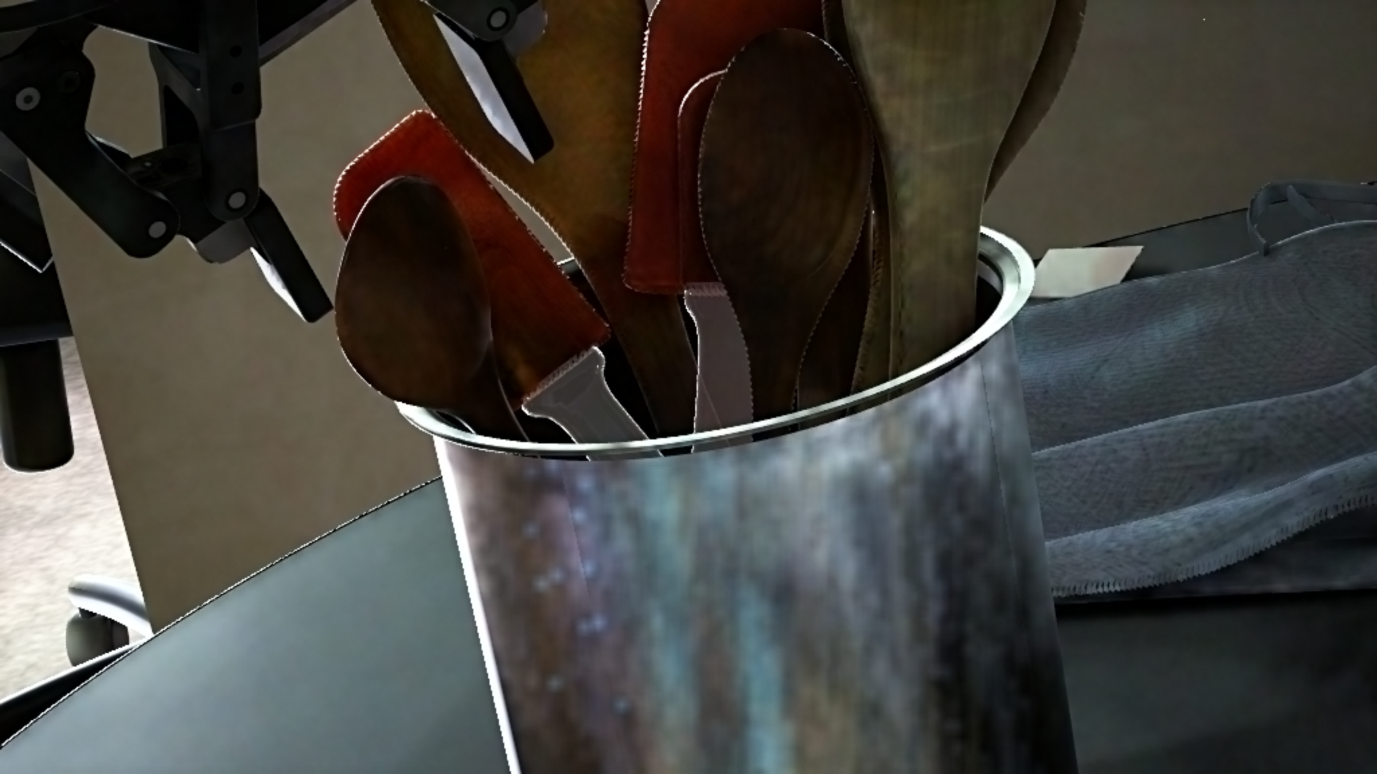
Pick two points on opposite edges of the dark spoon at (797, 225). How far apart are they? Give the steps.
Actual size ≈ 3.8 cm
Endpoints: (700, 225), (861, 225)
Size in pixels = 861 - 700 = 161 px
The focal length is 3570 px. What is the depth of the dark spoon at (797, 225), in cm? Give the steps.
Depth = focal length * actual size / size in pixels = 3570 * 3.8 / 161 = 84.3 cm
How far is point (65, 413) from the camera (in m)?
2.667
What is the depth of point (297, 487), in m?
1.732
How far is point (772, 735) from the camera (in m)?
0.756
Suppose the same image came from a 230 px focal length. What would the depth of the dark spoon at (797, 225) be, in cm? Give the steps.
Depth = focal length * actual size / size in pixels = 230 * 3.8 / 161 = 5.4 cm
